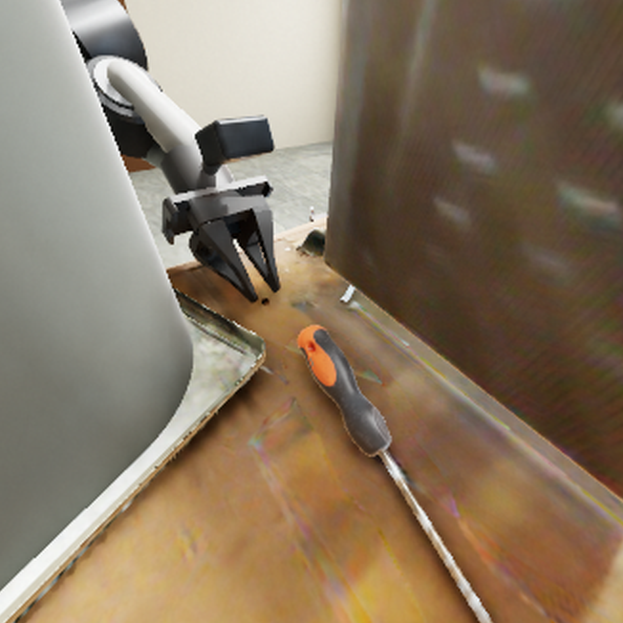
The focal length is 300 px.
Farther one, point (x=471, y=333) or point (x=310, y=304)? Point (x=310, y=304).
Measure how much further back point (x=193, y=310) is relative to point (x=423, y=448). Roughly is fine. 3 inches.
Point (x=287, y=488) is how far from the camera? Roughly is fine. 7 inches.
